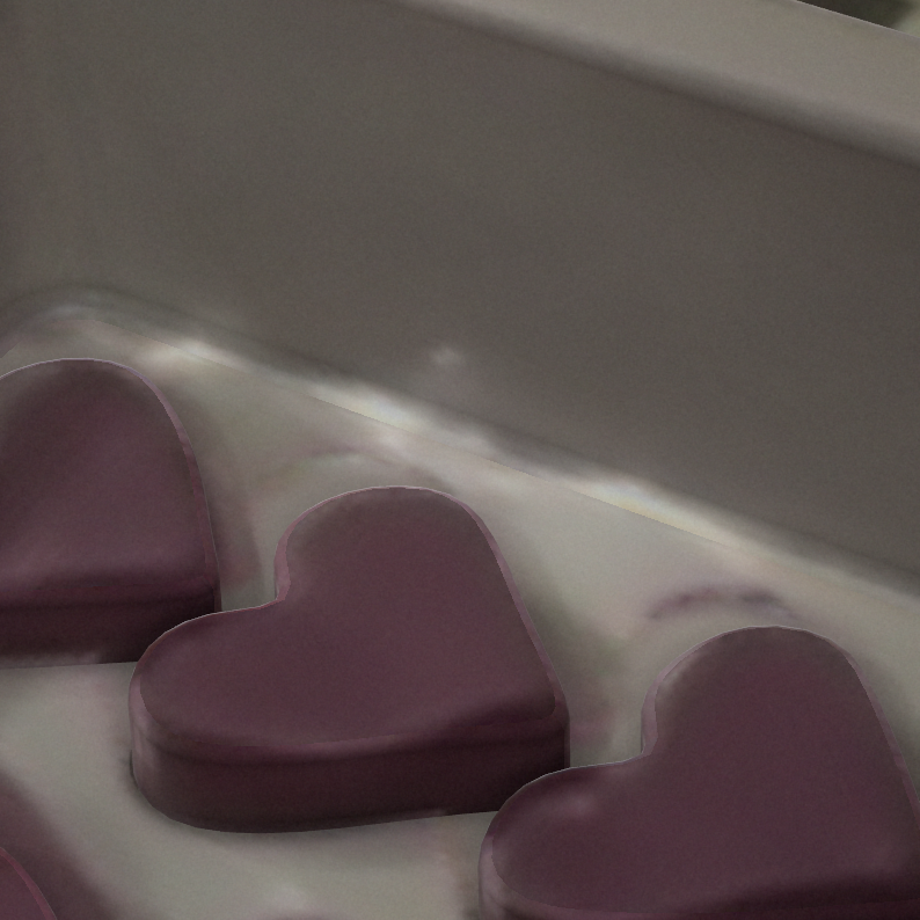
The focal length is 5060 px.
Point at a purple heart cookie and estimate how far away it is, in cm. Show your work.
Position in the image: (366, 667)
Edge pixels: (129, 682), (539, 637)
Span in pixels = √((539 - 129)² + (682 - 637)²) = 412 px
Actual span ≈ 4.0 cm
Depth = focal length × actual span / span in pixels = 5060 × 4.0 / 412 = 49.1 cm
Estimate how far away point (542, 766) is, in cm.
48.0
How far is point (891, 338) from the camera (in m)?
0.495
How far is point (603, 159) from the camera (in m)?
0.508
